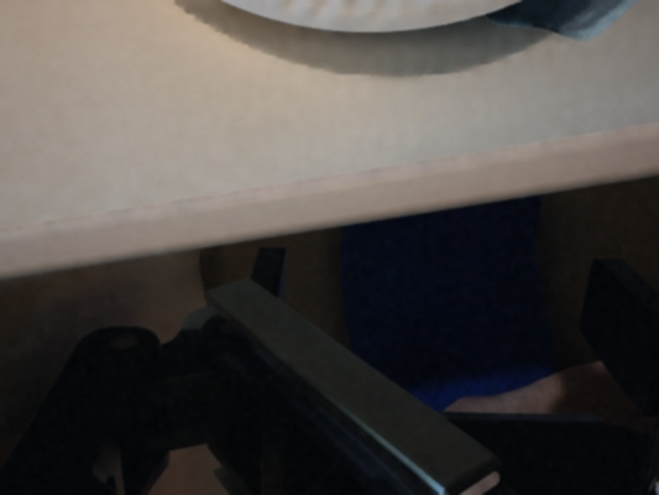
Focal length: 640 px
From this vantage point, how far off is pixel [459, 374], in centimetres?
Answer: Looks like 20.5 cm.
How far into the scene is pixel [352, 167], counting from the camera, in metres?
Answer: Roughly 0.221 m from the viewpoint.
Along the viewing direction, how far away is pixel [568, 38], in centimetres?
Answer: Maybe 21.5 cm.
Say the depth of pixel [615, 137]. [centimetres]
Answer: About 6.1 cm.
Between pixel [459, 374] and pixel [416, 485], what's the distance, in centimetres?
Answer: Estimated: 13.4 cm.
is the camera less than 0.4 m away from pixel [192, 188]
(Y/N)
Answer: Y
